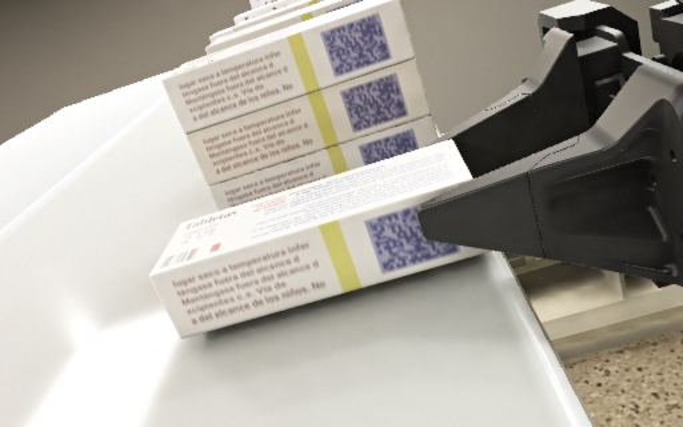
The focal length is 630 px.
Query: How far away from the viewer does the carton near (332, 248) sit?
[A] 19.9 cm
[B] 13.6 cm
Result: A
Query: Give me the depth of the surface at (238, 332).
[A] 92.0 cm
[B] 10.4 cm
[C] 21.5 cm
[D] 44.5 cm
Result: C
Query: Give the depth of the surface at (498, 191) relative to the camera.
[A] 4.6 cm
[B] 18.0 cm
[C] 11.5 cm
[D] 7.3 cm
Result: B
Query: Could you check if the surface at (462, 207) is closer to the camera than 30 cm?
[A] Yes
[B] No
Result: A
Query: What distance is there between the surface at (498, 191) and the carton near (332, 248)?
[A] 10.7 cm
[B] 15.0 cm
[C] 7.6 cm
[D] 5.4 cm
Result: D
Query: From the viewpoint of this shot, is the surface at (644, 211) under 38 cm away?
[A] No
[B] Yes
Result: B
